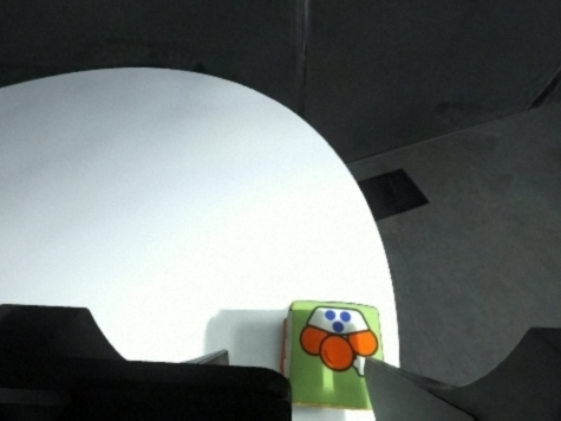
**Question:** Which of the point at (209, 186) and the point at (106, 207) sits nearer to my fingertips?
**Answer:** point at (209, 186)

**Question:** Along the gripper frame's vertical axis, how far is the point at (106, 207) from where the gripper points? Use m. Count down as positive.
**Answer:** 0.016

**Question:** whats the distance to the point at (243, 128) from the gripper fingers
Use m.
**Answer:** 0.432

